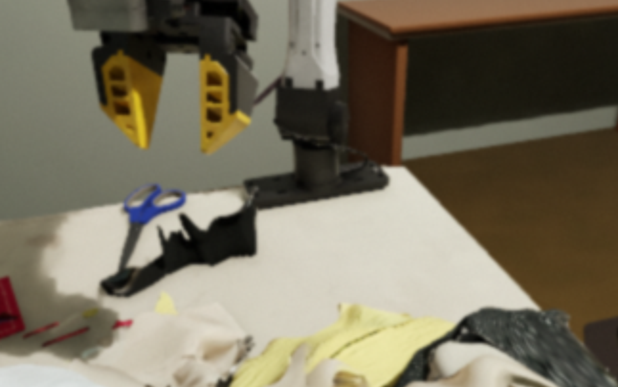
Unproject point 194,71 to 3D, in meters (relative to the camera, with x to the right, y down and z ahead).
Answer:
(-0.446, -0.469, 2.164)

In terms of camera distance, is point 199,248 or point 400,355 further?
point 199,248

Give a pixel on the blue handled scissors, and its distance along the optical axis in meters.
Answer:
(140, 211), 0.720 meters

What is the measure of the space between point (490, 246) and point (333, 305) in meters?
1.530

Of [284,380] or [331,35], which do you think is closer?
[284,380]

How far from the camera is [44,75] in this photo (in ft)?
6.635

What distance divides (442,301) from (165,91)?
183.2cm

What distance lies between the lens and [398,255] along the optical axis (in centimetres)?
62.4

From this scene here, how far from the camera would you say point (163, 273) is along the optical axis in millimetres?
599

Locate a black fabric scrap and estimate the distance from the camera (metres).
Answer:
(236, 227), 0.626 metres

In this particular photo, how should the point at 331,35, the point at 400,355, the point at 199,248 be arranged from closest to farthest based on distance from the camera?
the point at 400,355
the point at 199,248
the point at 331,35

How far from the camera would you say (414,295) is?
1.832 feet

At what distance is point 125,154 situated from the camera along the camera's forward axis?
7.319 ft

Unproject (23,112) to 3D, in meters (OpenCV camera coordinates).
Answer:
(-1.056, -0.296, 2.056)

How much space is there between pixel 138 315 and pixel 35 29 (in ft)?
5.775

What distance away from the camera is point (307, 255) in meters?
0.630

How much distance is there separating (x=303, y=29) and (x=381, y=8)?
146.5cm

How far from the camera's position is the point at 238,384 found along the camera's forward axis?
37.8cm

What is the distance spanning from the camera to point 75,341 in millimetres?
516
